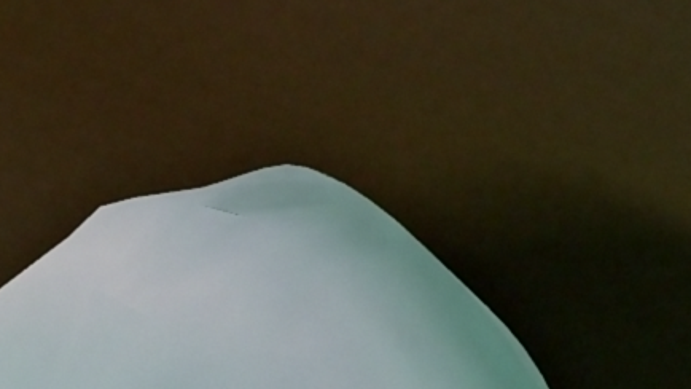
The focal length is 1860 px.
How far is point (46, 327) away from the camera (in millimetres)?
99

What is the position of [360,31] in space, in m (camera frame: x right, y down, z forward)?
(0.001, -0.013, 0.153)

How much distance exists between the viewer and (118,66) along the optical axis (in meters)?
0.151

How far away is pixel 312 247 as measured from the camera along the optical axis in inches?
3.85

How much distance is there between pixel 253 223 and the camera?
3.91 inches

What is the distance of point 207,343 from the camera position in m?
0.093

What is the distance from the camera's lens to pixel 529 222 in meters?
0.148

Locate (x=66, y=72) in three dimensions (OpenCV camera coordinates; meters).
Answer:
(-0.023, -0.010, 0.150)

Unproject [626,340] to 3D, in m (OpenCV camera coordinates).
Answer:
(0.021, 0.011, 0.145)

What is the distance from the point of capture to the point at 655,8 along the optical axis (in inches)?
6.10

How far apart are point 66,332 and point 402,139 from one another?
0.058m

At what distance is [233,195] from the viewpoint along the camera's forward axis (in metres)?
0.106

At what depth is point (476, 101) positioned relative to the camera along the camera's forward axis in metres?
0.151
